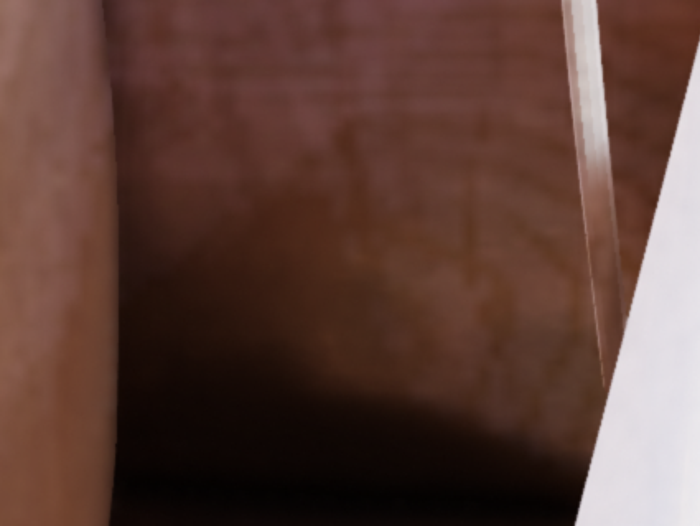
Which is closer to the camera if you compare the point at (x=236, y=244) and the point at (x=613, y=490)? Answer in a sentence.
The point at (x=613, y=490) is in front.
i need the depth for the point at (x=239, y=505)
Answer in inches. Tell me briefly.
Somewhere near 30.5 inches.
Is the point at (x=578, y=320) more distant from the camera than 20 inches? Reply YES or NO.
YES
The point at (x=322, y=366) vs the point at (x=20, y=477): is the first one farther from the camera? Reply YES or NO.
YES
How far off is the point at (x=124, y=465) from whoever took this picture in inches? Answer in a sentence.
The point at (x=124, y=465) sits about 30.5 inches away.
